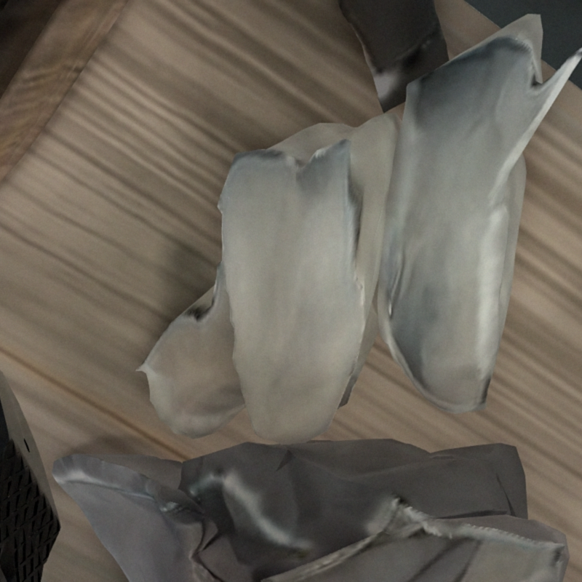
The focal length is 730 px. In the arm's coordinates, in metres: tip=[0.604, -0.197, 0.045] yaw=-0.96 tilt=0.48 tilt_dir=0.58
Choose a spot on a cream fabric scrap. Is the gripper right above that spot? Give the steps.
Cream fabric scrap: pixel (287, 303)
Going straight down, the gripper lands at: (389, 235)
Gap right in the picture ≈ -0.022 m
Gap up in the picture ≈ -0.011 m
Picture right, in the arm's axes = (cos(yaw), sin(yaw)) = (cos(-0.96), sin(-0.96)) = (0.574, -0.819)
Picture up, in the arm's axes = (-sin(yaw), cos(yaw)) = (0.819, 0.574)
Move = gap right × picture right + gap up × picture up = -0.022 × (0.574, -0.819) + (-0.011) × (0.819, 0.574) = (-0.022, 0.012) m
Target = tip + move = (0.604, -0.197) + (-0.022, 0.012) = (0.582, -0.185) m
Length of the move = √((-0.022)² + 0.012²) = 0.025 m
Lined up (within 0.02 m)? 0.025 ≥ 0.02, so no
